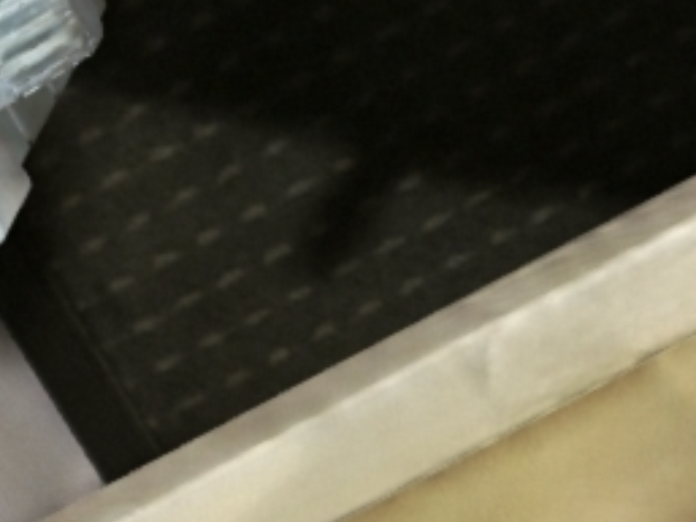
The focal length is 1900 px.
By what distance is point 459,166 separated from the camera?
1.013 metres

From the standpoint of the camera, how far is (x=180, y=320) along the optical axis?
40.41 inches

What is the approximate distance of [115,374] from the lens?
103.2cm

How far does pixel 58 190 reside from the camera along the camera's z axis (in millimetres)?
1005

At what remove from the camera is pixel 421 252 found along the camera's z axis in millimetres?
1024

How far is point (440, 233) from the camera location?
40.24 inches

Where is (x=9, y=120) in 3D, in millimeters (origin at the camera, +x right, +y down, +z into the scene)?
(-92, -38, 525)

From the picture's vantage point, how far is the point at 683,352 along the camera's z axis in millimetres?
313

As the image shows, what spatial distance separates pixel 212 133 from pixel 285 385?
0.472ft

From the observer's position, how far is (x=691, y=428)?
0.317 m

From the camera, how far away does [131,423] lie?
3.393ft

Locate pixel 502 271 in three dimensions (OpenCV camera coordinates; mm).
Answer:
(84, 6, 1029)

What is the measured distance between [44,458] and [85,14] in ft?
1.588

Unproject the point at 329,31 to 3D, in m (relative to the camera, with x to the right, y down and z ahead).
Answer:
(-0.010, -0.119, 0.992)
